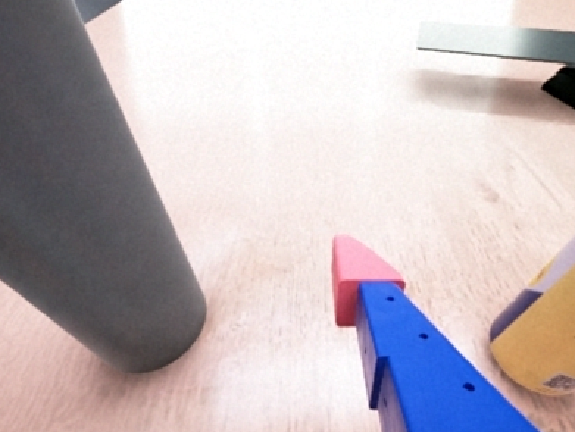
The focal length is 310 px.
which of the point at [430, 354] and the point at [106, 193] does the camera see from farther away
The point at [106, 193].
For this image, determine the depth of the point at [100, 212]. Measure in cm.
11.9 centimeters.
Guess how far the point at [390, 313] is from the lens. Measure in cm.
5.8 centimeters.
How far away from the viewer does the point at [502, 30] sit (cm)?
44.3 centimeters.
the point at [543, 388] further than 10 centimeters from cam
Yes or no?
Yes.
